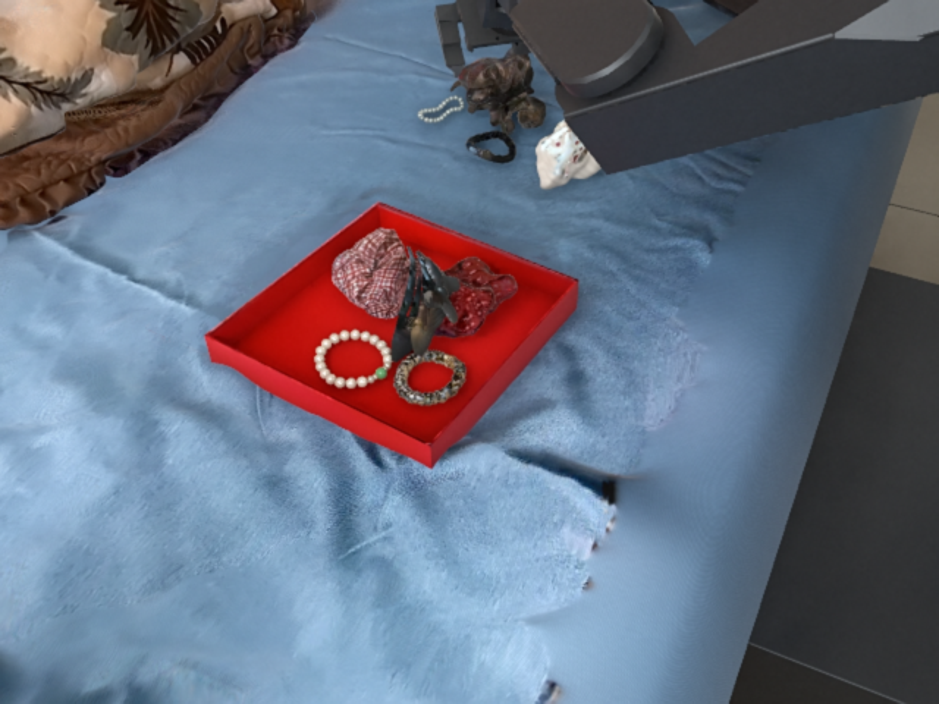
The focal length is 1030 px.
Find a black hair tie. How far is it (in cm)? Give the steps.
Pixel: (477, 137)
Endpoints: (466, 141), (516, 149)
Apparent size = √((516 - 466)² + (149 - 141)²) = 51 px
Actual size ≈ 5.8 cm
Distance = focal length × actual size / apparent size = 1030 × 5.8 / 51 = 117.1 cm
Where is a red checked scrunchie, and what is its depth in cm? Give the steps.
Pixel: (367, 273)
Endpoints: (352, 301), (404, 249)
Apparent size = √((404 - 352)² + (301 - 249)²) = 74 px
Actual size ≈ 6.8 cm
Distance = focal length × actual size / apparent size = 1030 × 6.8 / 74 = 94.6 cm
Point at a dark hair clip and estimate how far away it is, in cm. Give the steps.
Pixel: (443, 286)
Endpoints: (420, 356), (435, 264)
Apparent size = √((435 - 420)² + (356 - 264)²) = 93 px
Actual size ≈ 8.2 cm
Distance = focal length × actual size / apparent size = 1030 × 8.2 / 93 = 90.8 cm
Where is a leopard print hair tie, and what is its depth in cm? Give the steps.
Pixel: (401, 371)
Endpoints: (396, 371), (461, 384)
Apparent size = √((461 - 396)² + (384 - 371)²) = 66 px
Actual size ≈ 5.9 cm
Distance = focal length × actual size / apparent size = 1030 × 5.9 / 66 = 92.1 cm
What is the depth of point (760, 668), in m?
0.974
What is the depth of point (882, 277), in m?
1.325
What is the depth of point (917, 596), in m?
0.990
